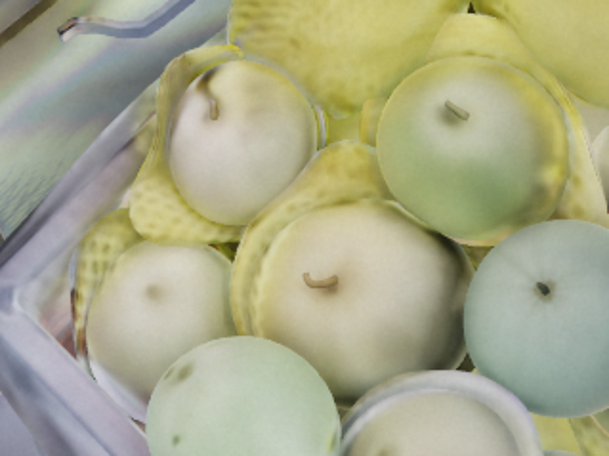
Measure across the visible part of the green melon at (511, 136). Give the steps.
True span ≈ 10.2 cm
Opposite edges: (421, 221), (565, 87)
Span in the image = √((565 − 421)² + (221 − 87)²) = 197 px
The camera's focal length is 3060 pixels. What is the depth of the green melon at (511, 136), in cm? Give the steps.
Depth = focal length × true span ÷ span in the image = 3060 × 10.2 ÷ 197 = 158.4 cm
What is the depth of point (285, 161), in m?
1.605
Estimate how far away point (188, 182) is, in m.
1.620
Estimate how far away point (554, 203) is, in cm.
159.8
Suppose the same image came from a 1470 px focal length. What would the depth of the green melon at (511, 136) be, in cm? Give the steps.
Depth = focal length × true span ÷ span in the image = 1470 × 10.2 ÷ 197 = 76.1 cm
